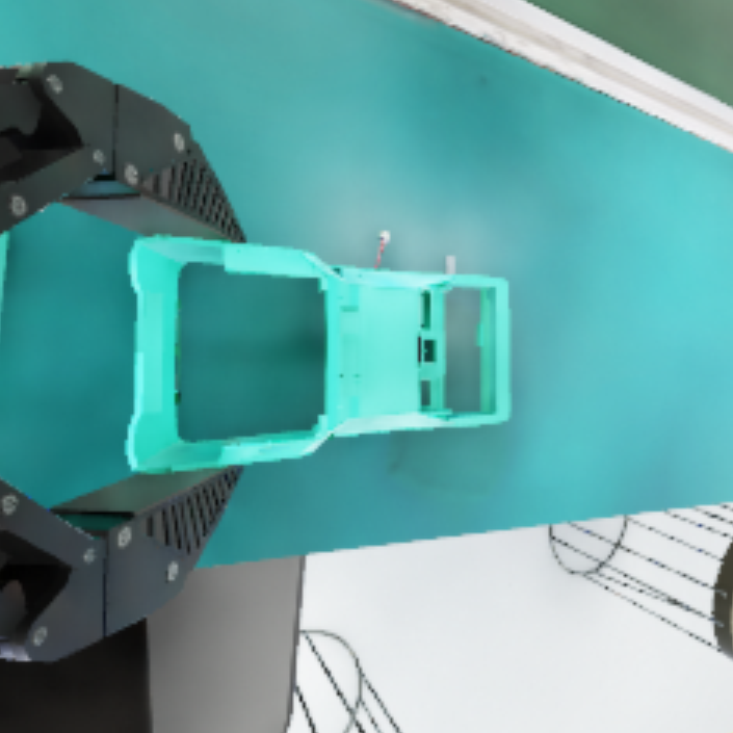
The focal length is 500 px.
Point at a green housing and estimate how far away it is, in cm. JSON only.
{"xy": [410, 310], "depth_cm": 23.8}
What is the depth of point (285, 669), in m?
0.71
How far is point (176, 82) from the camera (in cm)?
22.7
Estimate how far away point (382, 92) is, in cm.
27.5
